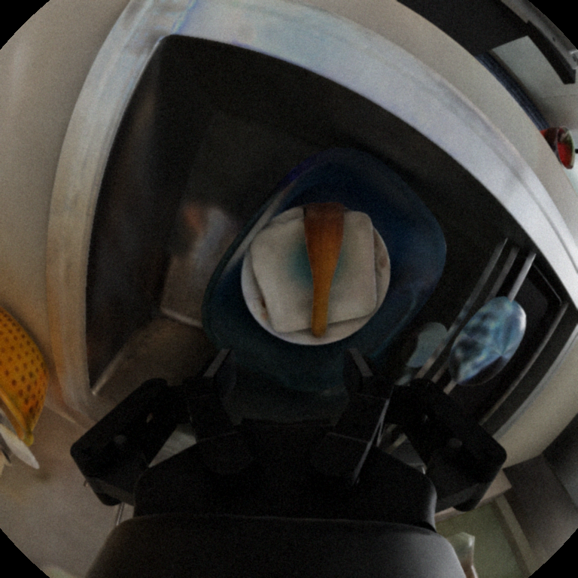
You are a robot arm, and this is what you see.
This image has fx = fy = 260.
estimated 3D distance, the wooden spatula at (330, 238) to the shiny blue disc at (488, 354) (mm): 244
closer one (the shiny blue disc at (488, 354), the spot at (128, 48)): spot at (128, 48)
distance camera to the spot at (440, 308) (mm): 439
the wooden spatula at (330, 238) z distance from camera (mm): 311
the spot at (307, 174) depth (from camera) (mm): 263
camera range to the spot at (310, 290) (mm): 384
